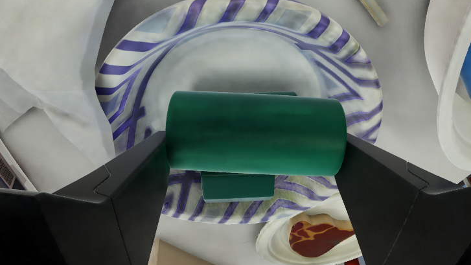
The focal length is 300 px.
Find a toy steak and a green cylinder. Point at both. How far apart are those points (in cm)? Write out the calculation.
Toy steak: at (323, 234), depth ~ 25.9 cm
Green cylinder: at (273, 142), depth ~ 9.5 cm
Difference in the image plane ~ 12.3 cm
Depth difference = 25.9 - 9.5 = 16.4 cm
Distance = sqrt(difference in the image plane**2 + depth difference**2) = sqrt(12.3**2 + 16.4**2) = 20.5 cm
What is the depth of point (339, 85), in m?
0.141
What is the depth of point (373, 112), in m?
0.132
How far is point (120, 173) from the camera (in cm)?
7.2
